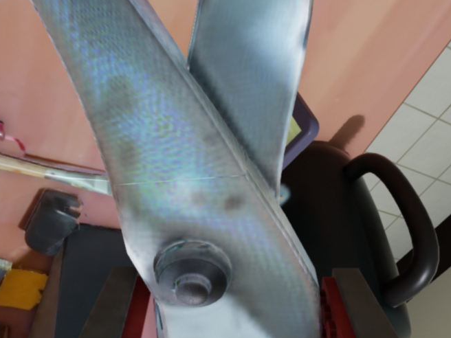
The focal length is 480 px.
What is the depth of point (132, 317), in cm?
7.7
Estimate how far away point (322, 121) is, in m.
0.418
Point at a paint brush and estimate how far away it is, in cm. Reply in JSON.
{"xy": [89, 183], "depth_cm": 40.4}
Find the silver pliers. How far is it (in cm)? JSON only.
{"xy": [223, 275], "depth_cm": 7.1}
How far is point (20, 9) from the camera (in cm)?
31.5
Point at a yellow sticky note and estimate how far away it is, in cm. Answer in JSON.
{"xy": [22, 285], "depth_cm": 47.4}
